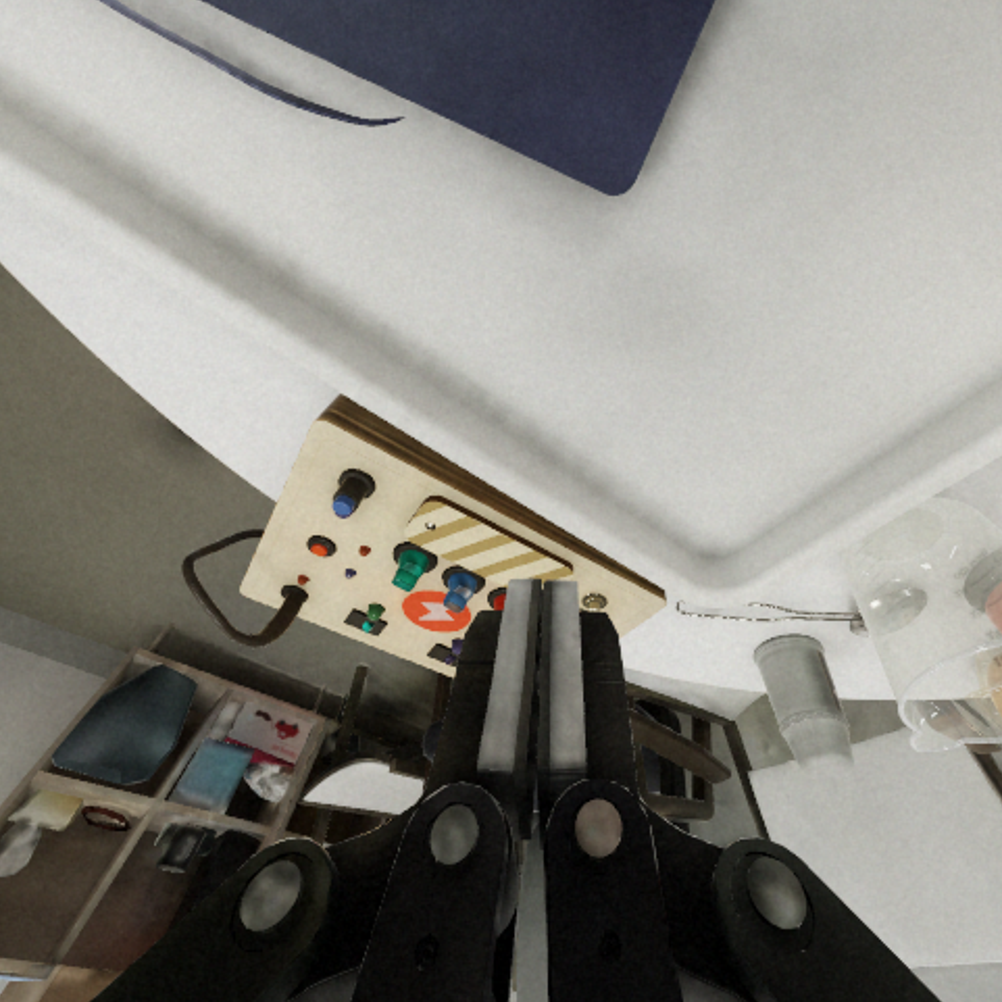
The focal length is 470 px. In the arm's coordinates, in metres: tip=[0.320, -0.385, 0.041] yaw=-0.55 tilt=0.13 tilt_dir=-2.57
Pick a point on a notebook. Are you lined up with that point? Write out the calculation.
Notebook: pixel (580, 48)
Spot straight below the gripper: (571, 362)
Offset right in the image ≈ 0.003 m
Offset up in the image ≈ 0.099 m
Image right, in the arm's axes = (cos(yaw), sin(yaw)) = (cos(-0.55), sin(-0.55)) = (0.853, -0.523)
Image up, in the arm's axes = (-sin(yaw), cos(yaw)) = (0.523, 0.853)
Move = offset right × image right + offset up × image up = 0.003 × (0.853, -0.523) + 0.099 × (0.523, 0.853) = (0.054, 0.083) m
Target = tip + move = (0.320, -0.385) + (0.054, 0.083) = (0.374, -0.302) m
Length of the move = √(0.054² + 0.083²) = 0.099 m
Lined up (within 0.02 m)? 0.099 ≥ 0.02, so no
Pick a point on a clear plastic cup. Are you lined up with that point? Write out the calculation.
Clear plastic cup: pixel (965, 617)
Spot straight below the gripper: (571, 362)
Offset right in the image ≈ 0.150 m
Offset up in the image ≈ -0.067 m
Image right, in the arm's axes = (cos(yaw), sin(yaw)) = (cos(-0.55), sin(-0.55)) = (0.853, -0.523)
Image up, in the arm's axes = (-sin(yaw), cos(yaw)) = (0.523, 0.853)
Move = offset right × image right + offset up × image up = 0.150 × (0.853, -0.523) + (-0.067) × (0.523, 0.853) = (0.093, -0.136) m
Target = tip + move = (0.320, -0.385) + (0.093, -0.136) = (0.413, -0.521) m
Length of the move = √(0.093² + (-0.136)²) = 0.165 m
Lined up (within 0.02 m)? 0.165 ≥ 0.02, so no
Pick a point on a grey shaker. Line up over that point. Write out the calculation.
Grey shaker: pixel (821, 755)
Spot straight below the gripper: (571, 362)
Offset right in the image ≈ 0.143 m
Offset up in the image ≈ -0.200 m
Image right, in the arm's axes = (cos(yaw), sin(yaw)) = (cos(-0.55), sin(-0.55)) = (0.853, -0.523)
Image up, in the arm's axes = (-sin(yaw), cos(yaw)) = (0.523, 0.853)
Move = offset right × image right + offset up × image up = 0.143 × (0.853, -0.523) + (-0.200) × (0.523, 0.853) = (0.017, -0.245) m
Target = tip + move = (0.320, -0.385) + (0.017, -0.245) = (0.337, -0.630) m
Length of the move = √(0.017² + (-0.245)²) = 0.246 m
Already lined up (within 0.02 m)? 0.246 ≥ 0.02, so no
